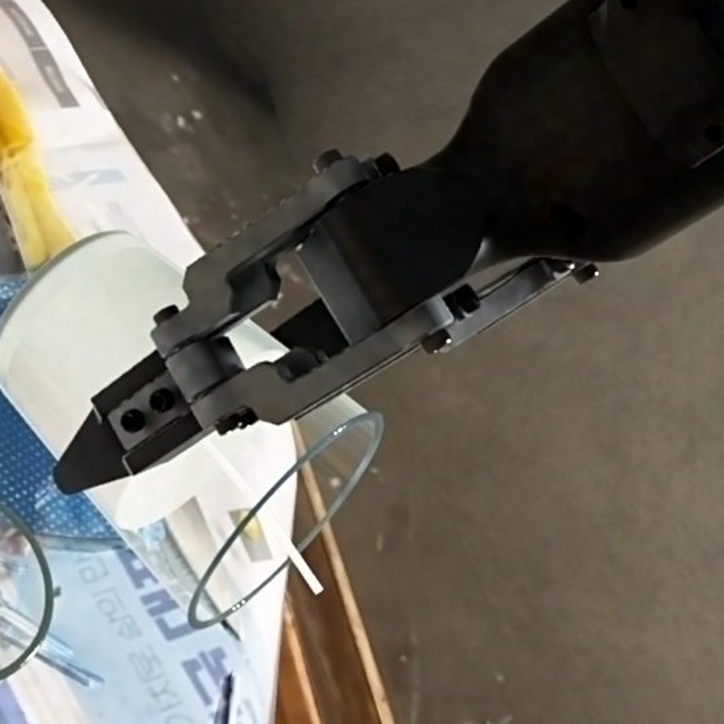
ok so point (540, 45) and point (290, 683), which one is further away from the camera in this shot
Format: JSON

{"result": "point (290, 683)"}

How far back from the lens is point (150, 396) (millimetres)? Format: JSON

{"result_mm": 289}

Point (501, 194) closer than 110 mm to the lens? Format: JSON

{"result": false}

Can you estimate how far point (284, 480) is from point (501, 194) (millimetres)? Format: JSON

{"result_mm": 83}

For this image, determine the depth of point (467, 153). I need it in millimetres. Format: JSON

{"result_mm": 265}

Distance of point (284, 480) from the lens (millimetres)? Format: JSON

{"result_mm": 306}

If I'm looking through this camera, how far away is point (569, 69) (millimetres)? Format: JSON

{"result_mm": 256}

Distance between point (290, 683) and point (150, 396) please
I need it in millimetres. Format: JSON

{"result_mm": 952}

